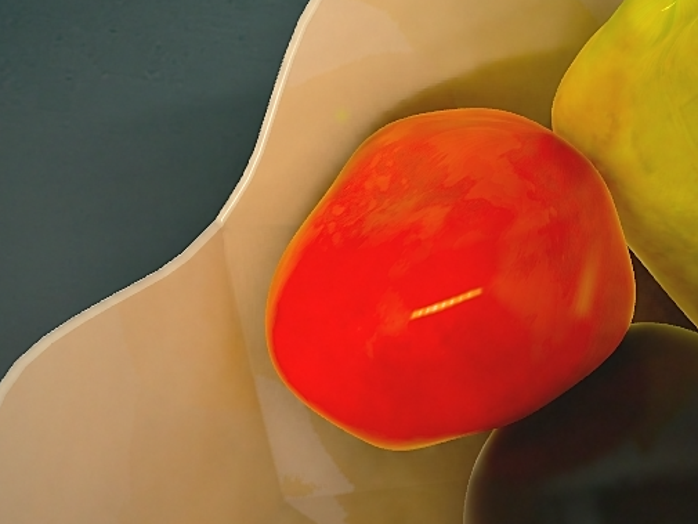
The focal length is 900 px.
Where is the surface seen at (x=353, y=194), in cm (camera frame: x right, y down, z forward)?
(0.1, -1.1, 14.2)

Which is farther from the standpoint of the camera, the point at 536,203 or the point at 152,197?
the point at 152,197

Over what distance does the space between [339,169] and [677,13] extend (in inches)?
3.01

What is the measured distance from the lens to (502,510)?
13.8 centimetres

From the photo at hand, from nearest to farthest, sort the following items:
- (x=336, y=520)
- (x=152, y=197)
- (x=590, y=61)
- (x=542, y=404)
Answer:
(x=590, y=61)
(x=542, y=404)
(x=336, y=520)
(x=152, y=197)

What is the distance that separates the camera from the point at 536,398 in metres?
0.134

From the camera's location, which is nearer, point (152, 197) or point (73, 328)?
point (73, 328)

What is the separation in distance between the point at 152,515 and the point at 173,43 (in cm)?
12.4

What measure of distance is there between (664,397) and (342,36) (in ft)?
0.251

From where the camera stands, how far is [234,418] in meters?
0.160

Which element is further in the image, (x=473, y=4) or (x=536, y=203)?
(x=473, y=4)

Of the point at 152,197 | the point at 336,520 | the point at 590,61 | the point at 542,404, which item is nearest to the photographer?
the point at 590,61

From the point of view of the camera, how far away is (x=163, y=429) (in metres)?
0.149

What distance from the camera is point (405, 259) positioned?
4.88 inches

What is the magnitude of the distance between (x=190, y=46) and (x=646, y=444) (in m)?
0.148

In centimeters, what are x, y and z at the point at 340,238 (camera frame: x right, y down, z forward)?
(-0.1, -0.4, 13.7)

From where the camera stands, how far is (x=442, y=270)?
4.81 inches

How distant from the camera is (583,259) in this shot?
5.09 inches

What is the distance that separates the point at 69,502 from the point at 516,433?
7.1 centimetres

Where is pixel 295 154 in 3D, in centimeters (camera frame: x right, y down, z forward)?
(-0.9, -1.9, 15.6)

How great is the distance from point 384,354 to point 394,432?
0.61 inches

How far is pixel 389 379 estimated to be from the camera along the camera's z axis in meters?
0.129

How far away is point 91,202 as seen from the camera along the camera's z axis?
214mm
